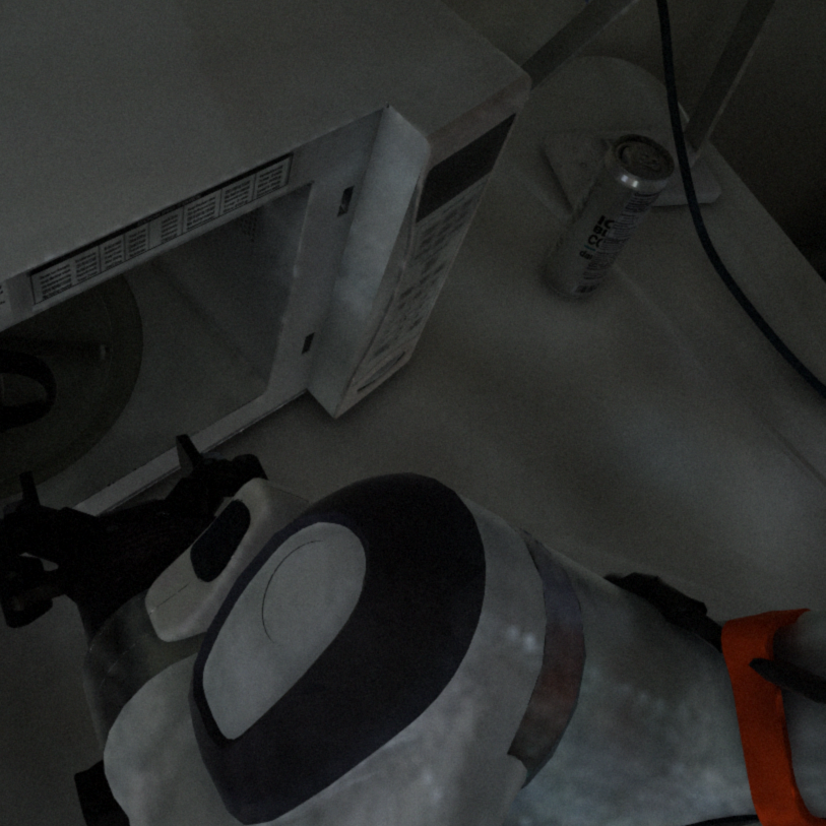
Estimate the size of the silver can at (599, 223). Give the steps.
Physical span ≈ 15.7 cm
Edge pixels: (555, 290), (655, 140)
Apparent span = √((655 - 555)² + (290 - 140)²) = 180 px
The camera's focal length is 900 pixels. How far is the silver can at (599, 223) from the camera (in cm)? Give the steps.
Depth = focal length × physical span / apparent span = 900 × 15.7 / 180 = 78.5 cm
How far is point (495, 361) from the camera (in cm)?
81.6
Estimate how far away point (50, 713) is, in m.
0.604
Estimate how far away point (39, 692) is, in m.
0.610
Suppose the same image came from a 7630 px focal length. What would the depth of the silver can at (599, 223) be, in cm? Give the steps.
Depth = focal length × physical span / apparent span = 7630 × 15.7 / 180 = 665.5 cm
